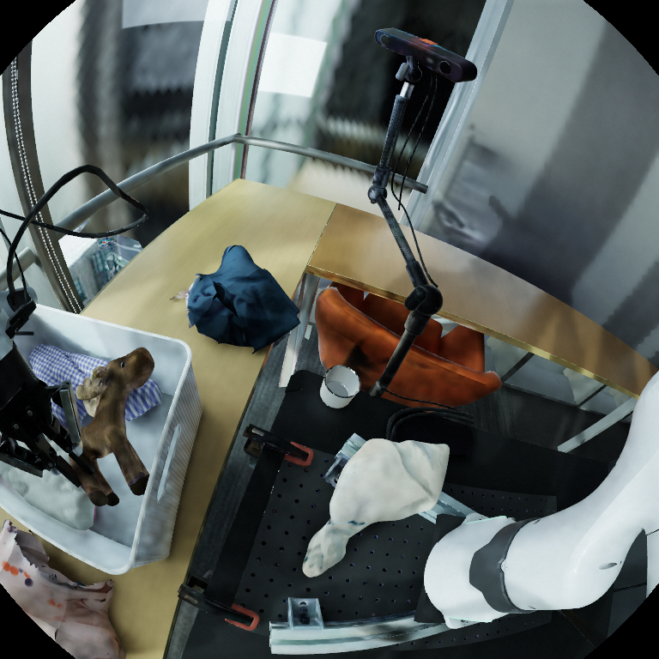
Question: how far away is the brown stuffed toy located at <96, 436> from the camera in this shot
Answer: 9.8 inches.

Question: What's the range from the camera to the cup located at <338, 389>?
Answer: 20.1 inches.

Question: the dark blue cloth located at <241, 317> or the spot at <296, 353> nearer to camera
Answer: The dark blue cloth located at <241, 317>.

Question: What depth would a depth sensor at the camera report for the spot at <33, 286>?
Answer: 16.7 inches.

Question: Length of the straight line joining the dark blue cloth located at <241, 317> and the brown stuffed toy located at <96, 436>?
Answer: 12.4 inches.

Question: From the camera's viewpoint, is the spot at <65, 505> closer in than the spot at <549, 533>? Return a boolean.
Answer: False

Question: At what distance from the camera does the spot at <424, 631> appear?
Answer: 8.6 inches.

